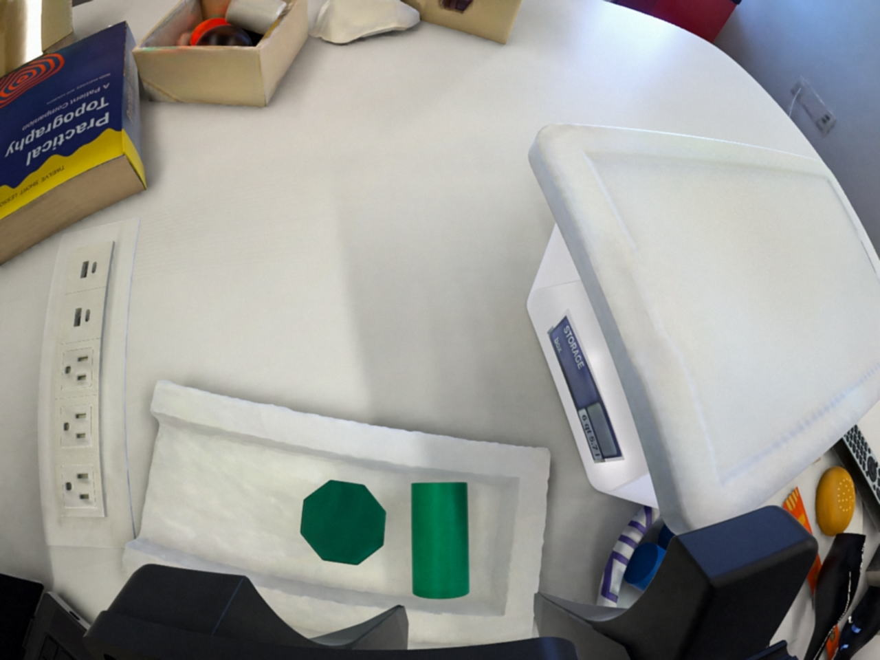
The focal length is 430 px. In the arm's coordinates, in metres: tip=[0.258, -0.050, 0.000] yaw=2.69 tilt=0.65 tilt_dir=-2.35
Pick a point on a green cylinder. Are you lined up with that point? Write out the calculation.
Green cylinder: pixel (434, 520)
Where the gripper would land, going straight down: (443, 582)
Error right in the image ~ -0.001 m
Error up in the image ~ 0.032 m
Image right, in the arm's axes = (cos(yaw), sin(yaw)) = (cos(2.69), sin(2.69)) = (-0.900, 0.436)
Image up, in the arm's axes = (-sin(yaw), cos(yaw)) = (-0.436, -0.900)
Move = error right * image right + error up * image up = -0.001 * (-0.900, 0.436) + 0.032 * (-0.436, -0.900) = (-0.013, -0.029) m
Goal = tip + move = (0.258, -0.050) + (-0.013, -0.029) = (0.245, -0.079) m
Distance to move = sqrt((-0.013)**2 + (-0.029)**2) = 0.032 m
Lined up (within 0.02 m)? 0.032 >= 0.02, so no
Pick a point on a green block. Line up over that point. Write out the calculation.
Green block: pixel (348, 524)
Where the gripper would land, going straight down: (443, 582)
Error right in the image ~ -0.042 m
Error up in the image ~ 0.034 m
Image right, in the arm's axes = (cos(yaw), sin(yaw)) = (cos(2.69), sin(2.69)) = (-0.900, 0.436)
Image up, in the arm's axes = (-sin(yaw), cos(yaw)) = (-0.436, -0.900)
Move = error right * image right + error up * image up = -0.042 * (-0.900, 0.436) + 0.034 * (-0.436, -0.900) = (0.023, -0.049) m
Goal = tip + move = (0.258, -0.050) + (0.023, -0.049) = (0.281, -0.099) m
Distance to move = sqrt(0.023**2 + (-0.049)**2) = 0.054 m
Already lined up (within 0.02 m)? 0.054 >= 0.02, so no
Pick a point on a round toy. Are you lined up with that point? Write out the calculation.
Round toy: pixel (842, 496)
Where the gripper would land, going straight down: (443, 582)
Error right in the image ~ 0.394 m
Error up in the image ~ -0.045 m (measured parallel to the ground, though from here the point appears above the landing spot)
Image right, in the arm's axes = (cos(yaw), sin(yaw)) = (cos(2.69), sin(2.69)) = (-0.900, 0.436)
Image up, in the arm's axes = (-sin(yaw), cos(yaw)) = (-0.436, -0.900)
Move = error right * image right + error up * image up = 0.394 * (-0.900, 0.436) + (-0.045) * (-0.436, -0.900) = (-0.335, 0.212) m
Goal = tip + move = (0.258, -0.050) + (-0.335, 0.212) = (-0.077, 0.162) m
Distance to move = sqrt((-0.335)**2 + 0.212**2) = 0.396 m
Lined up (within 0.02 m)? 0.396 >= 0.02, so no
